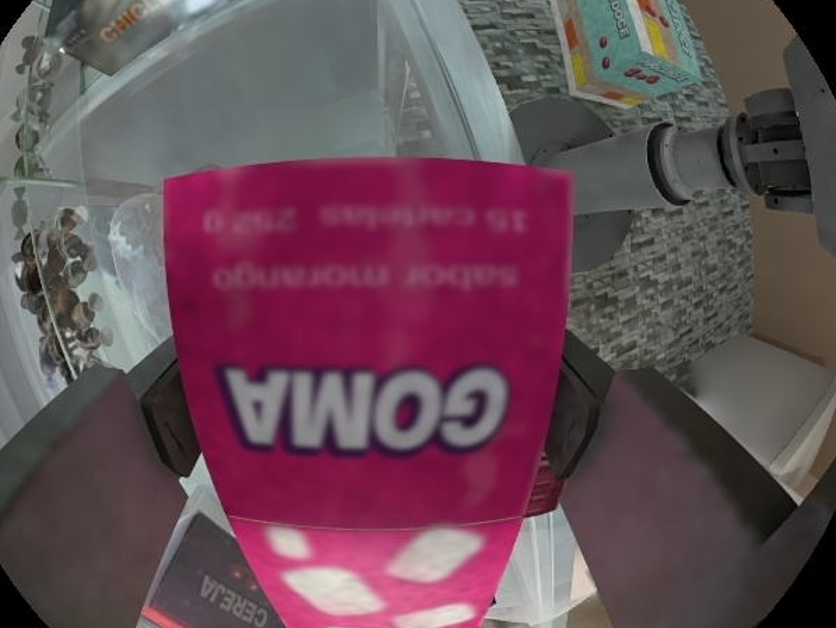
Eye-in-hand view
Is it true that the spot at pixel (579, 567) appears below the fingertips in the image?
yes

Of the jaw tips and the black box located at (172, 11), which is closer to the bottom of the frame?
the jaw tips

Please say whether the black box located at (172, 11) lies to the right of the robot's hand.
no

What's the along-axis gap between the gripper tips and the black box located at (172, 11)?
10.6 centimetres

